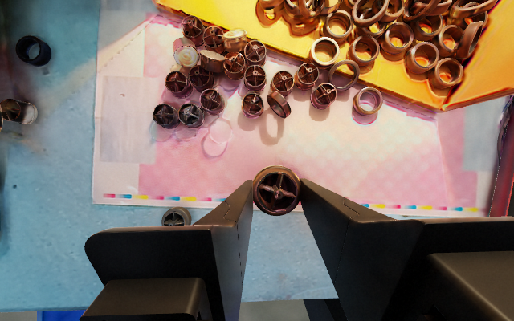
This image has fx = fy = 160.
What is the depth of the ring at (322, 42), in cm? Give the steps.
Actual span ≈ 3.4 cm
Opposite edges: (313, 63), (335, 41)
Span in the image = √((335 - 313)² + (63 - 41)²) = 31 px
Depth = focal length × actual span / span in the image = 160 × 3.4 / 31 = 17.5 cm
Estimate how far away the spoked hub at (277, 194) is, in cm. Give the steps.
Actual span ≈ 2.6 cm
Opposite edges: (277, 171), (277, 212)
Span in the image = 212 - 171 = 41 px
Depth = focal length × actual span / span in the image = 160 × 2.6 / 41 = 10.1 cm
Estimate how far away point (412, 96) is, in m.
0.19
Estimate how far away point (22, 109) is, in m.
0.18
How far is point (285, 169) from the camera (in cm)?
10.2
